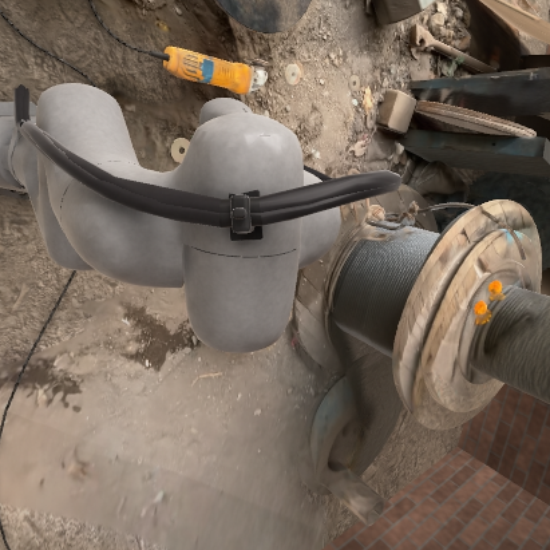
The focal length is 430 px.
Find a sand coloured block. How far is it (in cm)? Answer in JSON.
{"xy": [399, 114], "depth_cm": 148.8}
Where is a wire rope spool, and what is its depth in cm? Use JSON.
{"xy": [423, 312], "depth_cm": 111.9}
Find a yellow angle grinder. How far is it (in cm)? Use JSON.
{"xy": [182, 60], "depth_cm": 94.7}
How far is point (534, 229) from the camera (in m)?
1.37
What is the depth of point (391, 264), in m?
1.33
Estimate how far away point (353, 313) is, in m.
1.42
